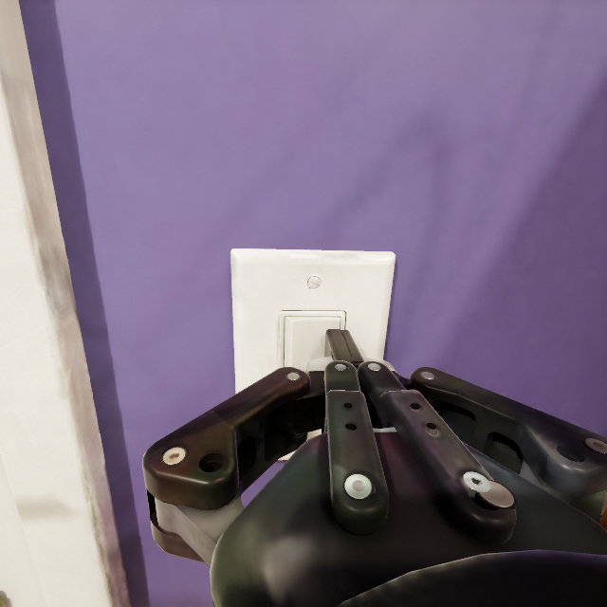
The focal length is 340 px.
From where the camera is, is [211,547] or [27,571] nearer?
[211,547]

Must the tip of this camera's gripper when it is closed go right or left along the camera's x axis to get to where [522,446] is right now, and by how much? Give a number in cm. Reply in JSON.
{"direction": "right", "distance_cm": 4.7}

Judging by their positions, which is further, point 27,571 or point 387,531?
point 27,571

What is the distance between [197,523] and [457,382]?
91 millimetres

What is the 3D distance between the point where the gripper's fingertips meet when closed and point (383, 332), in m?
0.03

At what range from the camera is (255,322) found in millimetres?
167

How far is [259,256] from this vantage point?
0.518ft

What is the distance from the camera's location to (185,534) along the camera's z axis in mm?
78

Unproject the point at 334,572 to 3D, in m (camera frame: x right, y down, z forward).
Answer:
(0.005, 0.048, 0.060)

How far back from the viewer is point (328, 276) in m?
0.16

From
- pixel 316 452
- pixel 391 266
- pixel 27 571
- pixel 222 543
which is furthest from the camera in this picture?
pixel 27 571

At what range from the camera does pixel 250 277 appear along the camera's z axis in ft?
0.52

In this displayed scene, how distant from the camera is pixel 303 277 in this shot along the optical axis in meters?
0.16

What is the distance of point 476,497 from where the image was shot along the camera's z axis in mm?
69

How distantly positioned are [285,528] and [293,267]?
11.1 centimetres

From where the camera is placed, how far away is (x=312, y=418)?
119 mm

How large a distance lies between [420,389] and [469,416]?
0.76 inches

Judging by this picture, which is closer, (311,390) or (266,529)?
(266,529)

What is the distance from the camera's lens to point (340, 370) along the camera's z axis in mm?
122

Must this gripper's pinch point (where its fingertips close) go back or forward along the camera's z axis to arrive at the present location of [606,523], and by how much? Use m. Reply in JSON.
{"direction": "forward", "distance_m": 0.033}

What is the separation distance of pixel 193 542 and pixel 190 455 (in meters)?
0.02

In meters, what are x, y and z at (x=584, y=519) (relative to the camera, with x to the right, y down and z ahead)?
(0.060, 0.046, 0.072)

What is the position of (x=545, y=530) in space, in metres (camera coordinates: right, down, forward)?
(0.050, 0.046, 0.069)

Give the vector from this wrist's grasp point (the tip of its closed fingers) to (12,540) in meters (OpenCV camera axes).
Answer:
(-0.197, 0.125, 0.037)

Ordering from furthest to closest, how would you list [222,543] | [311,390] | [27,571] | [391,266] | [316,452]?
[27,571] → [391,266] → [311,390] → [316,452] → [222,543]

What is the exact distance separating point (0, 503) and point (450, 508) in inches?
10.15

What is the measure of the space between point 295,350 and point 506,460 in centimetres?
9.5
